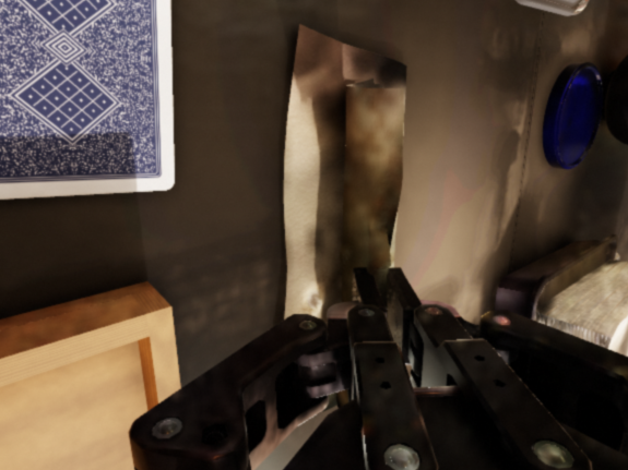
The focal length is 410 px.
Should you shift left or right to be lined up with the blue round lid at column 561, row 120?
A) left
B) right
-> B)
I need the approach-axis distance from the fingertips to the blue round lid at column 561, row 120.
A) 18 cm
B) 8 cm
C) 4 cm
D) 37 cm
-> A)
